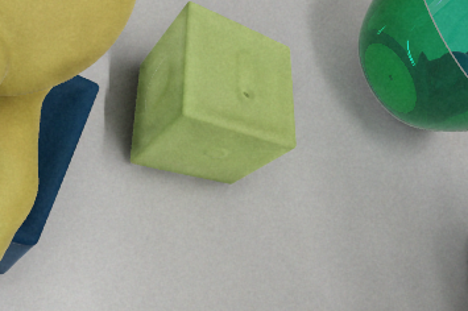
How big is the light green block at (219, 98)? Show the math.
Actual size ≈ 7.6 cm
Edges: (203, 178), (235, 21)
Size in the image = √((235 − 203)² + (178 − 21)²) = 160 px
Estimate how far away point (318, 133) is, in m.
0.282
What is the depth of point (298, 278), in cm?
22.9
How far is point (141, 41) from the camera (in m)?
0.222
